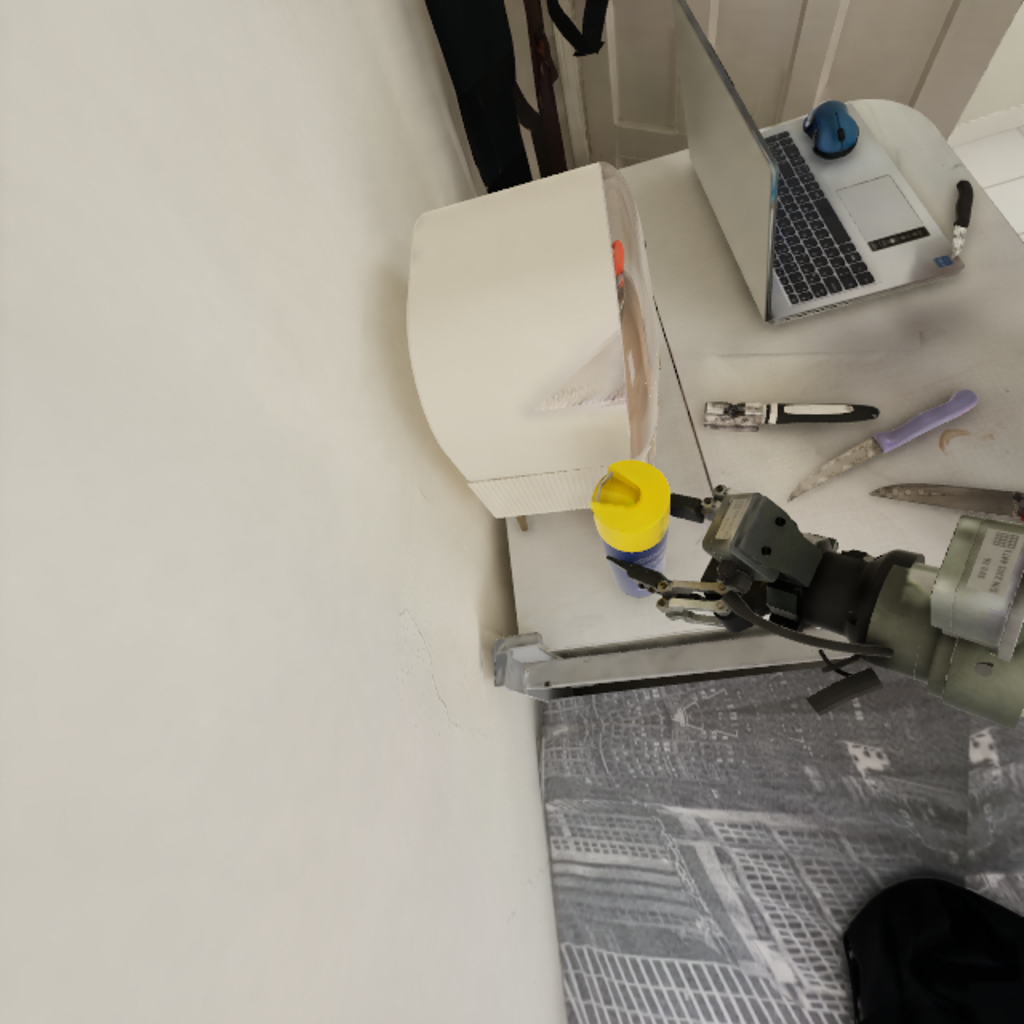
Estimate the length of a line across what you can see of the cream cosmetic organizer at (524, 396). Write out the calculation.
True span: about 30.5 cm
Edge pixels: (496, 192), (586, 506)
Span in pixels = sqrt((586 - 496)^2 + (506 - 192)^2) = 327 px
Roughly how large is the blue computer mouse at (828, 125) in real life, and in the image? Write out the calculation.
True span: about 9.1 cm
Edge pixels: (818, 104), (844, 156)
Span in pixels = sqrt((844 - 818)^2 + (156 - 104)^2) = 58 px
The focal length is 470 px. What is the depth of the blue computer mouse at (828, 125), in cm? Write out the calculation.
Depth = focal length * true span / span in pixels = 470 * 9.1 / 58 = 73.7 cm
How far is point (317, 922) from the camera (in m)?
0.229
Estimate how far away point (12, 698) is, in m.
0.137
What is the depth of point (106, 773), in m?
0.156
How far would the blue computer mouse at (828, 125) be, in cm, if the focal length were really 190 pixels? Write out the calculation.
Depth = focal length * true span / span in pixels = 190 * 9.1 / 58 = 29.8 cm
